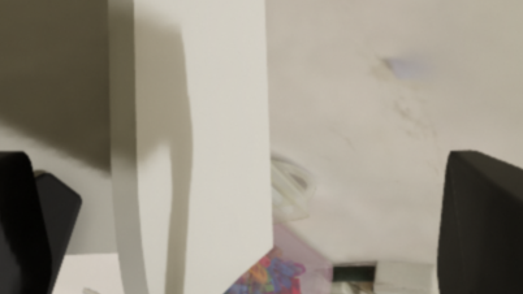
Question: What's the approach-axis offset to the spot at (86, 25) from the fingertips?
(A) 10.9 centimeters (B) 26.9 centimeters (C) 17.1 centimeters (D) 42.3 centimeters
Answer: (C)

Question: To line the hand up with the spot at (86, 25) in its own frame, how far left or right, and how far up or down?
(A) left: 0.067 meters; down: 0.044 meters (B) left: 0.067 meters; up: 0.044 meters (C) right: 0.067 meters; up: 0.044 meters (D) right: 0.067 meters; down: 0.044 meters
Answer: (A)

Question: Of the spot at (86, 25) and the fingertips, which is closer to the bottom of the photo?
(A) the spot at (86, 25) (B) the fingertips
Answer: (B)

